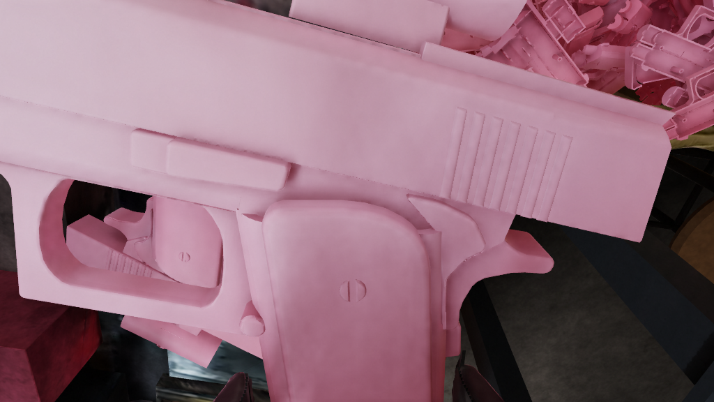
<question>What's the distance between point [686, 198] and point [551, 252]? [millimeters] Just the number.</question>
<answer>391</answer>
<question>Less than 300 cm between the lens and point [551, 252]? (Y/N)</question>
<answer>Y.</answer>
